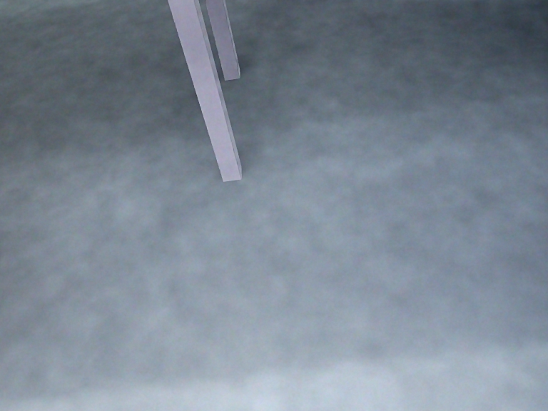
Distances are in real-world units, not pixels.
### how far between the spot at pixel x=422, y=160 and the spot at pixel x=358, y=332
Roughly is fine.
Taking depth into account, the spot at pixel x=422, y=160 and the spot at pixel x=358, y=332 are 17 inches apart.

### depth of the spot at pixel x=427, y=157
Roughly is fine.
Along the camera's viewing axis, the spot at pixel x=427, y=157 is 44 inches out.

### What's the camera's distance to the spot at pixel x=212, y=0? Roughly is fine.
The photo places the spot at pixel x=212, y=0 at a depth of 48 inches.

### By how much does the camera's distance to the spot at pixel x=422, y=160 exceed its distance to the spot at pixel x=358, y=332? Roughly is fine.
With the spot at pixel x=358, y=332 set to zero depth, the spot at pixel x=422, y=160 sits at 9 inches.

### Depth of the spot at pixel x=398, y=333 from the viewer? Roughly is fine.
The distance from the camera to the spot at pixel x=398, y=333 is 34 inches.

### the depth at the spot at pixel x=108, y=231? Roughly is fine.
The range from the camera to the spot at pixel x=108, y=231 is 43 inches.

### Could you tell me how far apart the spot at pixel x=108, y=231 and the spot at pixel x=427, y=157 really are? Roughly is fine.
A straight line from the spot at pixel x=108, y=231 to the spot at pixel x=427, y=157 would be 28 inches long.

